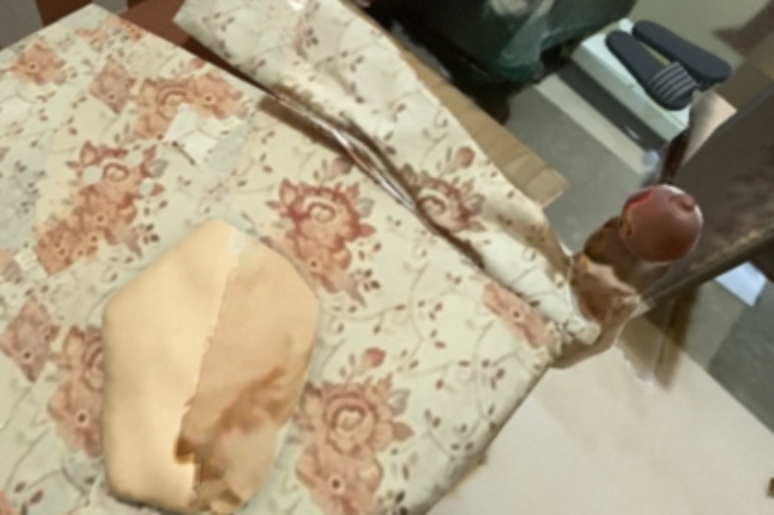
(1) would the peach cloth at <239, 371> be more than 10 inches across
Solution: no
(2) Between the dark slipper at <660, 78> and the peach cloth at <239, 371>, which is at greater depth? Reply in plain English.
Solution: The dark slipper, it's more distant.
(3) How far are the dark slipper at <660, 78> and the peach cloth at <239, 371> from each other? Reply in plain English.
Solution: Estimated: 44.3 inches.
